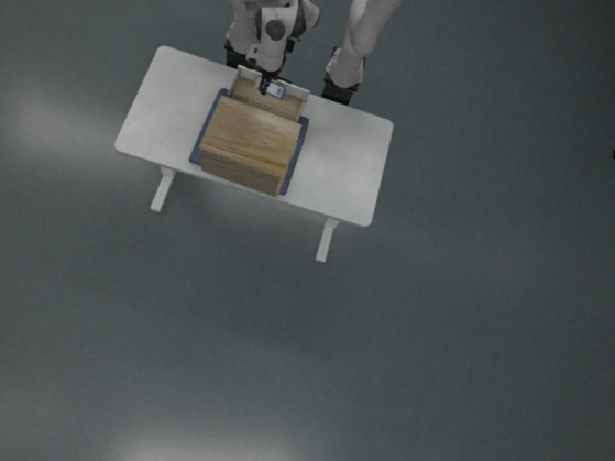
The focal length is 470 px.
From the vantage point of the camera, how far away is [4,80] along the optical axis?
2806 millimetres

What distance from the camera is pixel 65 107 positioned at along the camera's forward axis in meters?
2.82

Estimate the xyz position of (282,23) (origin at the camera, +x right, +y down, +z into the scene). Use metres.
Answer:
(-0.085, -0.692, 1.596)

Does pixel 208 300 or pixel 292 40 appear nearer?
pixel 292 40

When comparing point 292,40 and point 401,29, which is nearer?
point 292,40

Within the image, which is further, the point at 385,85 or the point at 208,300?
the point at 385,85

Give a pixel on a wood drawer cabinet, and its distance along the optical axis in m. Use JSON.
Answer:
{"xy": [271, 128], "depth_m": 1.896}

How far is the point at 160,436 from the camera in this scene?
2.35 m

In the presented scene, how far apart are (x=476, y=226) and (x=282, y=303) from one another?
1355 millimetres

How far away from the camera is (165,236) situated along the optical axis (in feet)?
8.78

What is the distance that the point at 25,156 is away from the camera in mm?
2681

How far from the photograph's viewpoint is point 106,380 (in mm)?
2384

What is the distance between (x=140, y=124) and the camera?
2.07m

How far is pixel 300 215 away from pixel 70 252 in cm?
130.3

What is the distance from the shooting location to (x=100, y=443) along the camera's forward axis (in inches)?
90.12

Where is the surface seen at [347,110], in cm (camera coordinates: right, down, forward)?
(19.0, -57.4, 228.3)

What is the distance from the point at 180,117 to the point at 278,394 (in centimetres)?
149.4

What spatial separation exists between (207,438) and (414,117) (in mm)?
2359
